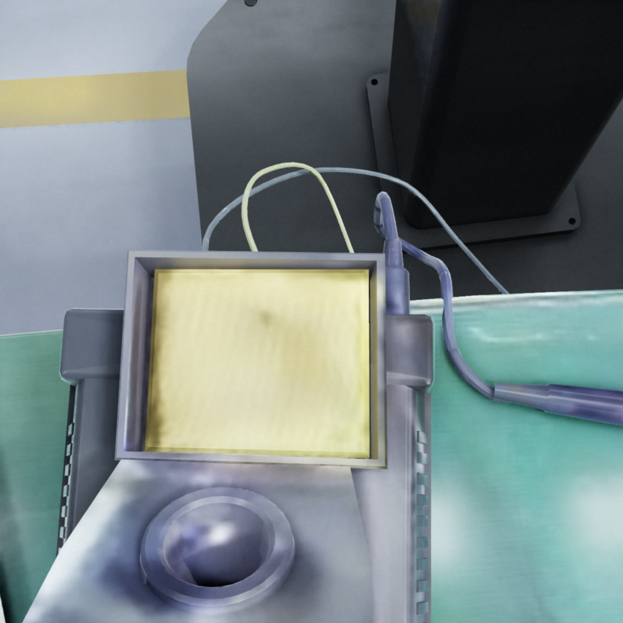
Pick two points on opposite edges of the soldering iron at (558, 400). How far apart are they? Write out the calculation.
Real size ≈ 1.1 cm
Edges: (557, 414), (560, 384)
Apparent size = sqrt((560 - 557)^2 + (414 - 384)^2) = 30 px
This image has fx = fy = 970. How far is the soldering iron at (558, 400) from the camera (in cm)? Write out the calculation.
Depth = focal length * real size / apparent size = 970 * 1.1 / 30 = 35.6 cm
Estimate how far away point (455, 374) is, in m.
0.379
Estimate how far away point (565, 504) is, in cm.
36.7
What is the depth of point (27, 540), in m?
0.371
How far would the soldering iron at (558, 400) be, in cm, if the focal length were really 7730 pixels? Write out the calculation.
Depth = focal length * real size / apparent size = 7730 * 1.1 / 30 = 283.4 cm
